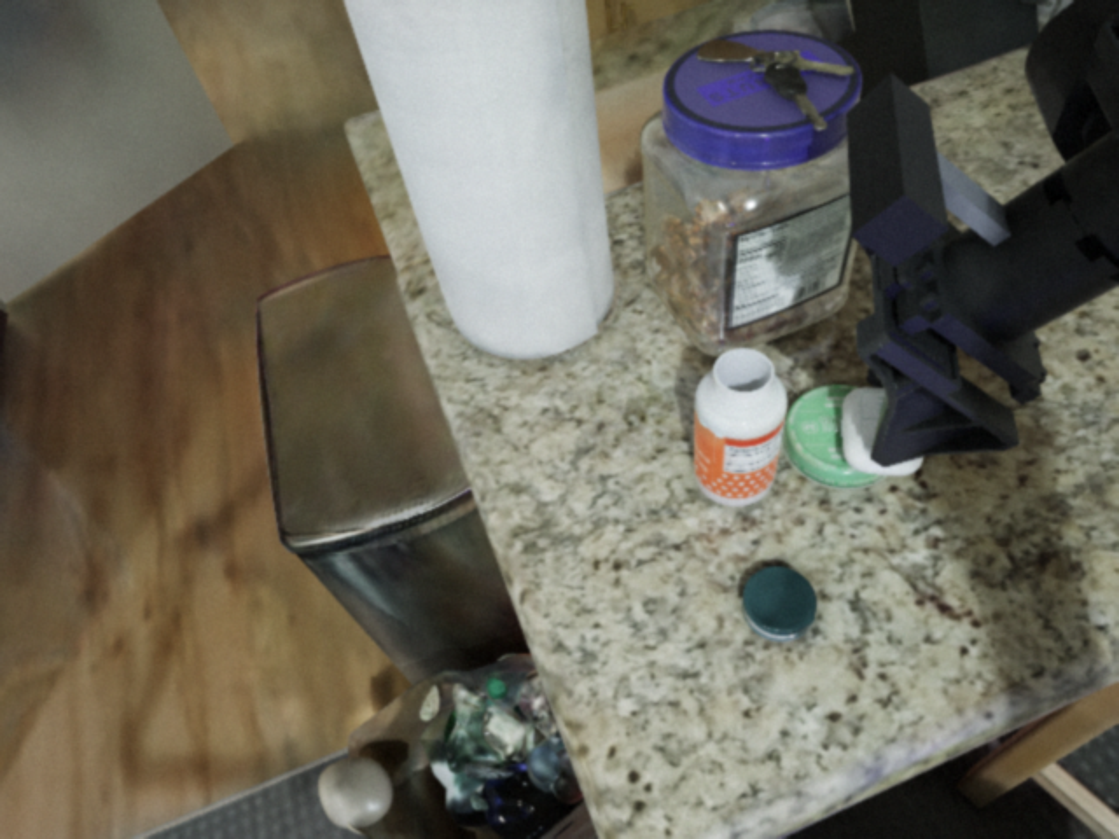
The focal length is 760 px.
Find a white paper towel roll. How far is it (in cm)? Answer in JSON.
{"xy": [481, 180], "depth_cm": 44.8}
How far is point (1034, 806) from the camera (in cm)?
117.7
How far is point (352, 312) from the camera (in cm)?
108.9
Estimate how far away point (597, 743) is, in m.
0.40
